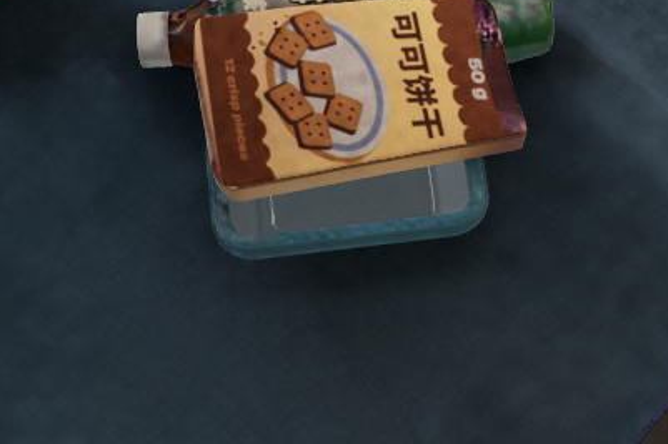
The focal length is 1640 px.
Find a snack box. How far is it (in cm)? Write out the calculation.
Position in the image: (262, 132)
Edge pixels: (201, 113), (506, 56)
Size in the image = √((506 − 201)² + (113 − 56)²) = 310 px
Physical size ≈ 15.9 cm
Depth = focal length × physical size ÷ size in the image = 1640 × 15.9 ÷ 310 = 84.1 cm
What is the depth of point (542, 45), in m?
0.901
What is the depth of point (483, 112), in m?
0.834
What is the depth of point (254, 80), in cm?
83.6
